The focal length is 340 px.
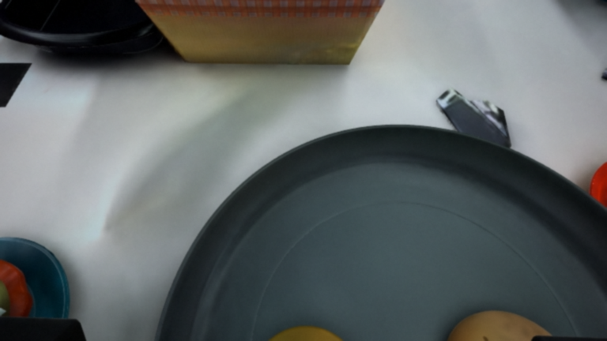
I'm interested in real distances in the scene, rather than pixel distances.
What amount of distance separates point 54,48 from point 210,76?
0.137 meters

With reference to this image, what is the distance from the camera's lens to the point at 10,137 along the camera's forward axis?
257mm

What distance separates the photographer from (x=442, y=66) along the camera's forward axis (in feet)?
0.965

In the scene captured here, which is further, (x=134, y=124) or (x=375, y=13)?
(x=134, y=124)

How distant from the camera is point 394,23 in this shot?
324mm

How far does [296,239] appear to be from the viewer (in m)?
0.208

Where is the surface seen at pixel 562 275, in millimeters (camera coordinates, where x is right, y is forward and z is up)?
(148, 196, -60)

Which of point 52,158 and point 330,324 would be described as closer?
point 330,324

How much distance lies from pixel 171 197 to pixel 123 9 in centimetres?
21.9

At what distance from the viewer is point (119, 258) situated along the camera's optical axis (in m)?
0.210

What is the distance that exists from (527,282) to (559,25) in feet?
0.860

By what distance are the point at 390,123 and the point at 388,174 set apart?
0.052m

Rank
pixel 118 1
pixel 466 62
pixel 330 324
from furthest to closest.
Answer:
1. pixel 118 1
2. pixel 466 62
3. pixel 330 324

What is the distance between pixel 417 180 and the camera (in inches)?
8.97

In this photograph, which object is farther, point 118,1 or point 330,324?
point 118,1

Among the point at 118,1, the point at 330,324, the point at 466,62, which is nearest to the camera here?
the point at 330,324

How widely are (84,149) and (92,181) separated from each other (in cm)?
3.1

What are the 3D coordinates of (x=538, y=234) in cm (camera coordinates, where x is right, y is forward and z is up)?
(14.3, 20.8, -3.9)

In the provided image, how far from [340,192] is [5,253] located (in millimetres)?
206

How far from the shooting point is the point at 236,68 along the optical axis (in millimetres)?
294

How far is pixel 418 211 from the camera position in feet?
0.711

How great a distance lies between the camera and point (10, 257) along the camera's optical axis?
0.203 meters

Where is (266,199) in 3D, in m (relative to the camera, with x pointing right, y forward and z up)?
(-0.022, 0.209, -0.018)
